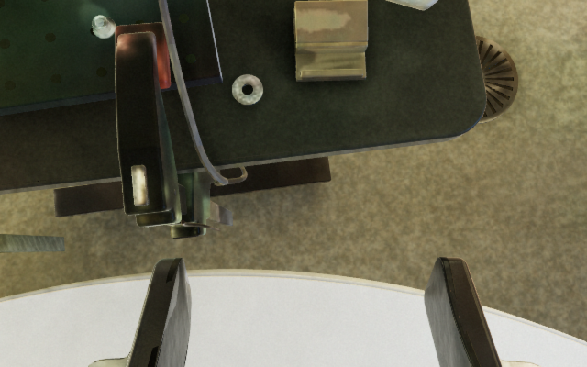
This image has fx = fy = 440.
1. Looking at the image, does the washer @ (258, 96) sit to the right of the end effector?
no
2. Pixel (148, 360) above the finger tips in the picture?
no
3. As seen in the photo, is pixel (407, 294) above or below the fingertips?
below
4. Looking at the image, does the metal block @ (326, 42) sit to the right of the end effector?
yes
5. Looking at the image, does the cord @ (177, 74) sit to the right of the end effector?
no
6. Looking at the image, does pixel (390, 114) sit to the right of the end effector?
yes
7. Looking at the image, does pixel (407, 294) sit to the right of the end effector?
yes
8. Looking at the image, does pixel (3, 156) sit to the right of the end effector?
no
